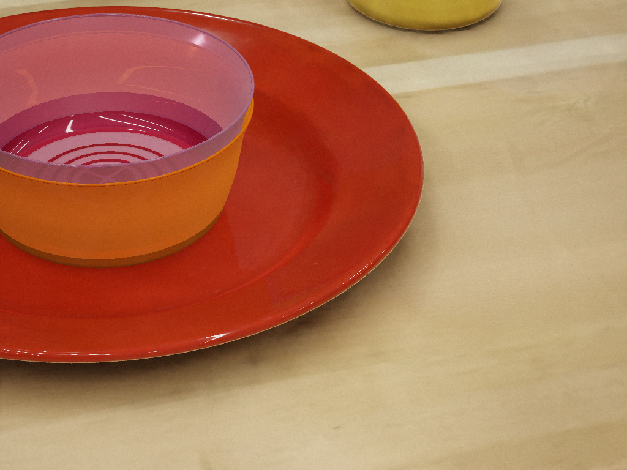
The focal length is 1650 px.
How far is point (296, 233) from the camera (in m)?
0.659
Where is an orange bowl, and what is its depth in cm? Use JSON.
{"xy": [101, 227], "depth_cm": 61.3}
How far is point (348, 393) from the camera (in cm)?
58.7
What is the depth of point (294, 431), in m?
0.570
